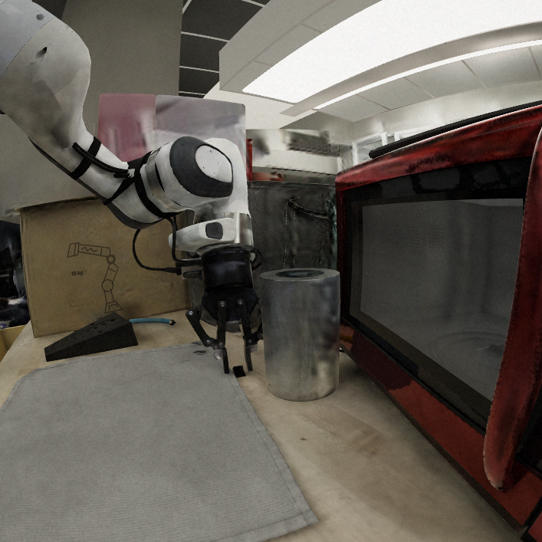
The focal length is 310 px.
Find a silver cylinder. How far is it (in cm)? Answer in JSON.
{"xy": [291, 354], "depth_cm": 35.4}
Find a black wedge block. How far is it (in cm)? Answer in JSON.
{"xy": [114, 337], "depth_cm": 55.7}
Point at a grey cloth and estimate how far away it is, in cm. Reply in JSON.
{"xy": [149, 498], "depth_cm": 20.5}
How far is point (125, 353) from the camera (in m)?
0.514
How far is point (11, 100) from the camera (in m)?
0.172
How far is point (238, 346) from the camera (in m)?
0.563
